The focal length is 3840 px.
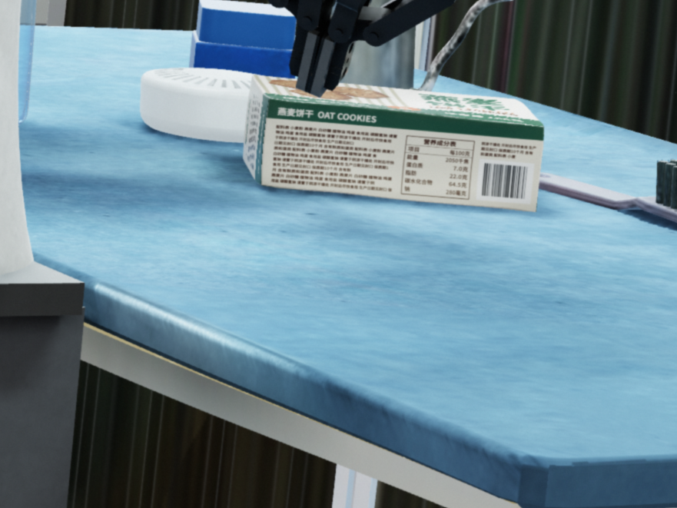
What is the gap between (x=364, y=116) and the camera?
2.02 m

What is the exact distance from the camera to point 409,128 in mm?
2024

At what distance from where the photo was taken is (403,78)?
2.39 metres

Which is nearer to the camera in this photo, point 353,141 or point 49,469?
point 49,469

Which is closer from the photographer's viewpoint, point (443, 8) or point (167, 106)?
point (443, 8)

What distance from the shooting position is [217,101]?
216.5 cm

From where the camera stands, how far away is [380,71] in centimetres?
237.8

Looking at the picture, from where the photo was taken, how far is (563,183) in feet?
6.94

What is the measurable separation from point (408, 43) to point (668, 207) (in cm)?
39.2

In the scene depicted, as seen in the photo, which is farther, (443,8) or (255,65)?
(255,65)

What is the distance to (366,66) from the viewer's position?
2.38 meters

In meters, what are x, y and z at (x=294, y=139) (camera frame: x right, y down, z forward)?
(-0.023, -0.060, 2.018)

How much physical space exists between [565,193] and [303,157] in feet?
0.54

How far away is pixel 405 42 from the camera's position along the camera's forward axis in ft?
7.83

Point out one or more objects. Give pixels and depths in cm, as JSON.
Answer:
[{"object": "cookie box", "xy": [368, 127], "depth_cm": 202.2}, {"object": "white handheld fan", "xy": [193, 101], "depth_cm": 216.7}]

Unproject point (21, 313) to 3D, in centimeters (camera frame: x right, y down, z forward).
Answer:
(-13.4, 2.5, 162.4)

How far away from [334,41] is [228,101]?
23.4cm

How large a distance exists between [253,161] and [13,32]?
1.375 feet
